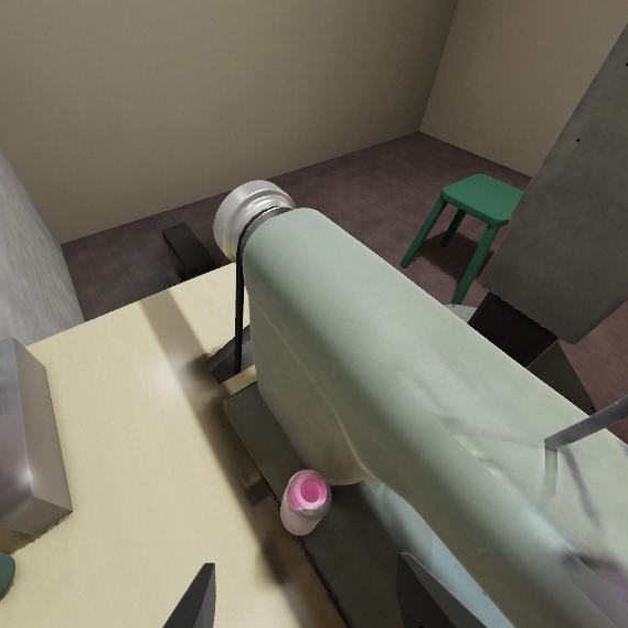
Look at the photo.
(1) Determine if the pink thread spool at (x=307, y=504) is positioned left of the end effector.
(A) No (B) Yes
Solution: (A)
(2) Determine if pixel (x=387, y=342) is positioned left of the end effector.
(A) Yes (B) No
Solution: (B)
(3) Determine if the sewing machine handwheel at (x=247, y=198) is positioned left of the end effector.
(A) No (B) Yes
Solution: (B)
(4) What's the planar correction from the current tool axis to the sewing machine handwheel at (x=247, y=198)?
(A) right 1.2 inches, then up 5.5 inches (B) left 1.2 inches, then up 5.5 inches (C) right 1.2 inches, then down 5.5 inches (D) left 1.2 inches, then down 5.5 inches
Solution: (B)
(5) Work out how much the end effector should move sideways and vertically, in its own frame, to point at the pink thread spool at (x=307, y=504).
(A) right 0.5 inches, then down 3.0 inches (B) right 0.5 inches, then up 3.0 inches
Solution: (A)
